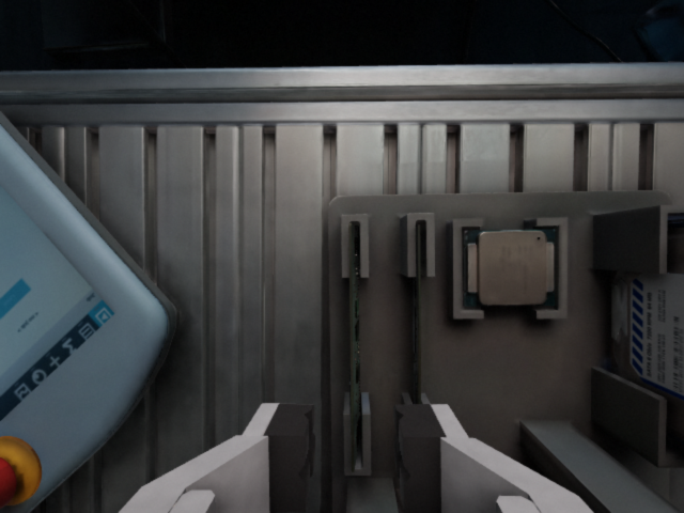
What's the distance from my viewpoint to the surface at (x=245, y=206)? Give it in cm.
19.5 centimetres.

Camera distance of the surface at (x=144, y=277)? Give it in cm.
16.7 centimetres.

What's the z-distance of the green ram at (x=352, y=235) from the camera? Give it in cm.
15.9 centimetres.

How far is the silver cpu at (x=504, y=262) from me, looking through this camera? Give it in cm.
16.7 centimetres.

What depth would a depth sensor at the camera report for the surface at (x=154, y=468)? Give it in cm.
21.3 centimetres.

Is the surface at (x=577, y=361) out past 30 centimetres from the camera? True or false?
False.

